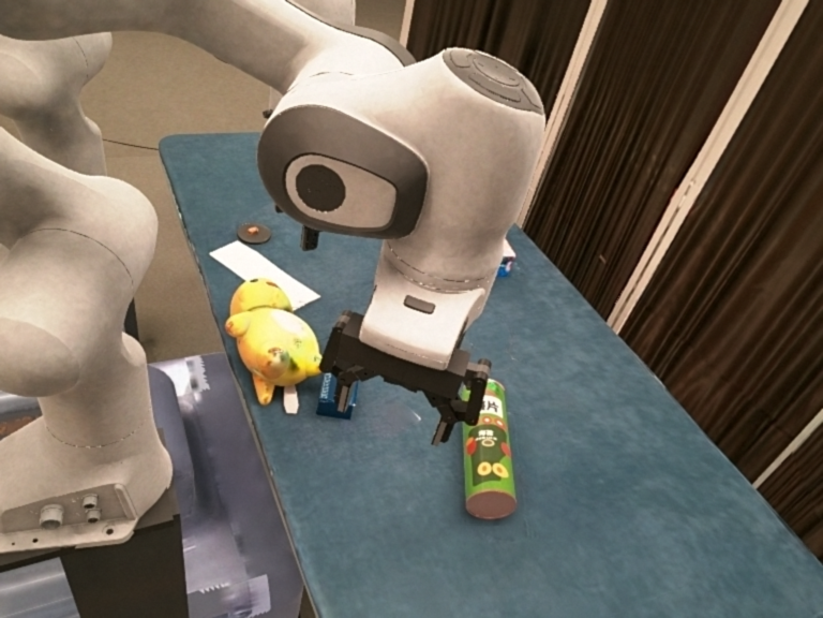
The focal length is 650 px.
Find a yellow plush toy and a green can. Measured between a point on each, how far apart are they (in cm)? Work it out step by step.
Yellow plush toy: at (293, 344), depth ≈ 94.0 cm
Green can: at (492, 500), depth ≈ 86.6 cm
Difference across the image ≈ 34.7 cm
Depth difference = 94.0 − 86.6 = 7.4 cm
Straight-line distance = √(difference across the image² + depth difference²) = √(34.7² + 7.4²) = 35.5 cm
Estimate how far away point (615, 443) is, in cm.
104.2
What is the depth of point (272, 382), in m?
0.95
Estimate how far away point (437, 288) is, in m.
0.45
